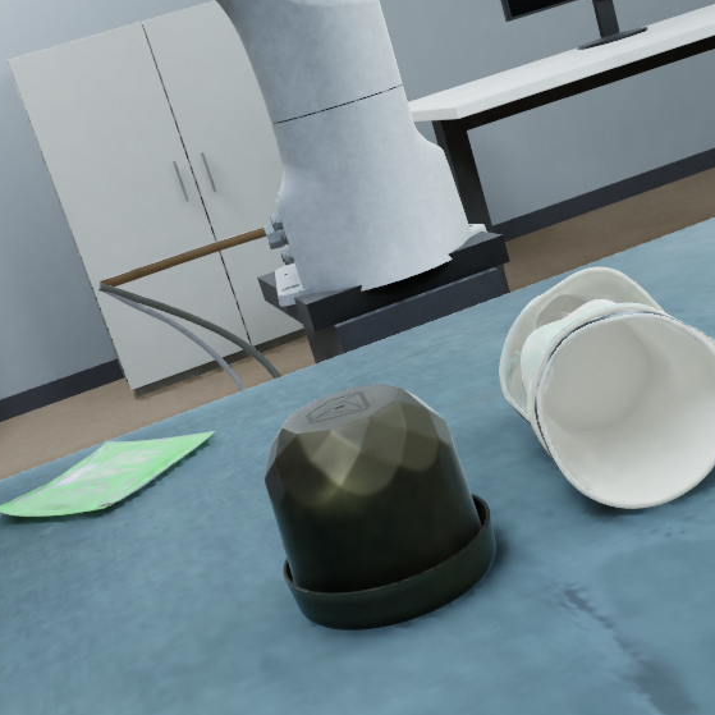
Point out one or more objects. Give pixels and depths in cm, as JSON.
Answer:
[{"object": "green sachet packet", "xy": [136, 468], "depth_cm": 67.7}, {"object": "cream container", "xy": [622, 413], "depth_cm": 51.6}]

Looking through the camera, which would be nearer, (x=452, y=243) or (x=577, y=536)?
(x=577, y=536)

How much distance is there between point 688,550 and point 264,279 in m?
0.717

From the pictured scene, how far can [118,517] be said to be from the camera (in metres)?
0.618

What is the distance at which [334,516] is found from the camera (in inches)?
15.95

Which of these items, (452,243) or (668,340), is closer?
(668,340)

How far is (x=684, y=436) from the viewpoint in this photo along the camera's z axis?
46.4 centimetres

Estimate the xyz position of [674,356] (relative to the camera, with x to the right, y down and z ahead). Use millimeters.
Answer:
(130, -1, 473)

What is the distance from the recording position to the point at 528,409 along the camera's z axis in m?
0.442

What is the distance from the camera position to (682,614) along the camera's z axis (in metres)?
0.361

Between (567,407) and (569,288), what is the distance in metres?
0.054

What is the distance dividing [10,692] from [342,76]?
565mm

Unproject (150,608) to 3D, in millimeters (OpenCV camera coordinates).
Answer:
(-87, 106, 492)

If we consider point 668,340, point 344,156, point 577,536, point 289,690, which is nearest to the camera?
point 289,690

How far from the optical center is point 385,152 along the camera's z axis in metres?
0.905

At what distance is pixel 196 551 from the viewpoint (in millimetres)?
537

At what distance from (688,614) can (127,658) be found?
0.712 feet

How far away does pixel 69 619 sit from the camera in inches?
19.92
